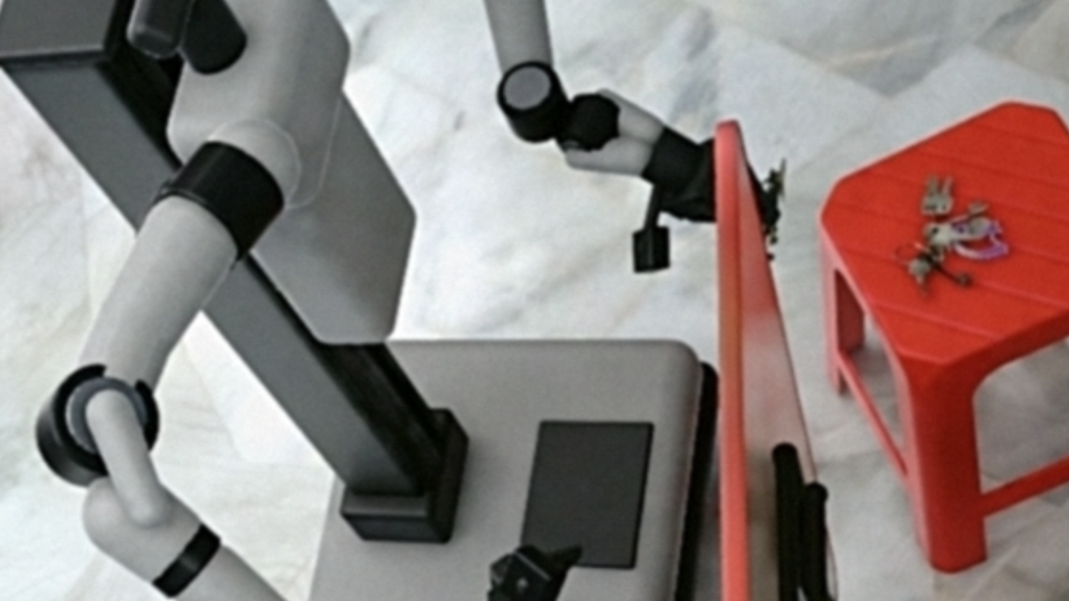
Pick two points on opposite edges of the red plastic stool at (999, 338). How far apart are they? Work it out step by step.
Actual size: about 45.1 cm
Opposite edges: (916, 142), (1061, 485)
Size in pixels = sqrt((1061 - 916)^2 + (485 - 142)^2) = 372 px
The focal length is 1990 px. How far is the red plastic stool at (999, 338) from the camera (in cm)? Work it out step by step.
Depth = focal length * actual size / size in pixels = 1990 * 45.1 / 372 = 241.3 cm
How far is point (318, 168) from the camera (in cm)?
180.3
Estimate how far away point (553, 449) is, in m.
2.539
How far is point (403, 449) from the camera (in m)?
2.393
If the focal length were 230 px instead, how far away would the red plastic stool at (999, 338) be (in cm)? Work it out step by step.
Depth = focal length * actual size / size in pixels = 230 * 45.1 / 372 = 27.9 cm
